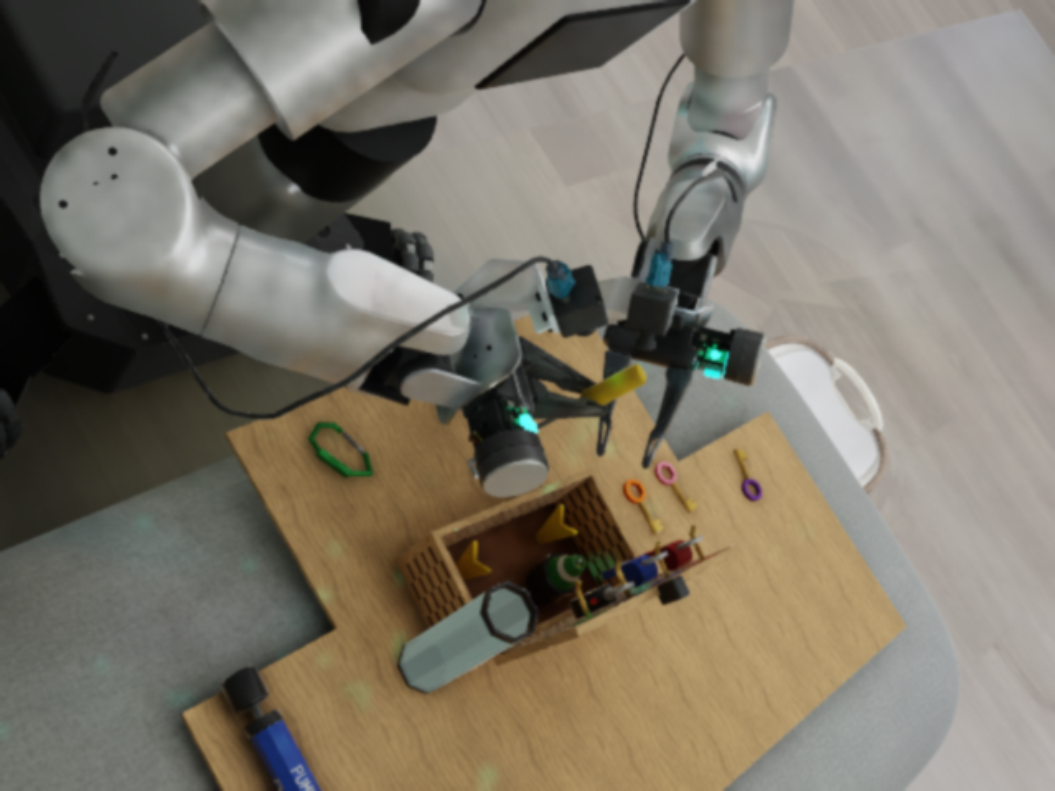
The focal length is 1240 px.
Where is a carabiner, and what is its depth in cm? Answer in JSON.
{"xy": [342, 468], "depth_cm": 95.2}
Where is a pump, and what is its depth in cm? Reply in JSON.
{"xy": [276, 755], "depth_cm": 81.0}
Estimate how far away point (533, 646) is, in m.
0.842
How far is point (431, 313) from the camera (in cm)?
70.1
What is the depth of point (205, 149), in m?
0.662
